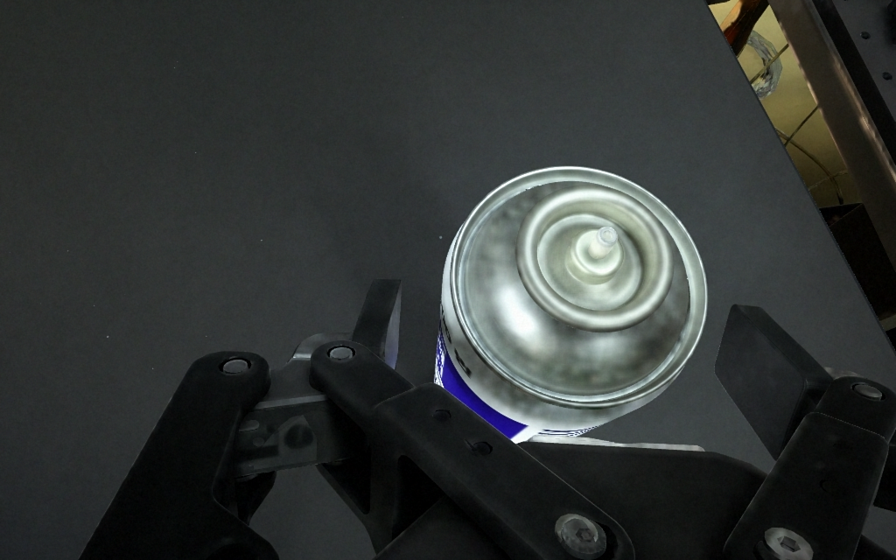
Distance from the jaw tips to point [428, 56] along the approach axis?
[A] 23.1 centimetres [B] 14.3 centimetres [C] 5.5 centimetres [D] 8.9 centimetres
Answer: [A]
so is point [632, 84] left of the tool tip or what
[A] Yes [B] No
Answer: [B]
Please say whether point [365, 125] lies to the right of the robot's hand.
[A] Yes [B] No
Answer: [B]
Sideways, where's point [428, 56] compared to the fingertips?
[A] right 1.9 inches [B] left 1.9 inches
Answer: [B]
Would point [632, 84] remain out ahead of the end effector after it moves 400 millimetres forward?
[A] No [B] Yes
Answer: [A]
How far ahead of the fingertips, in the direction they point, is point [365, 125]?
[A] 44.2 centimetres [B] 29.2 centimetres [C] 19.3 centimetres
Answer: [C]
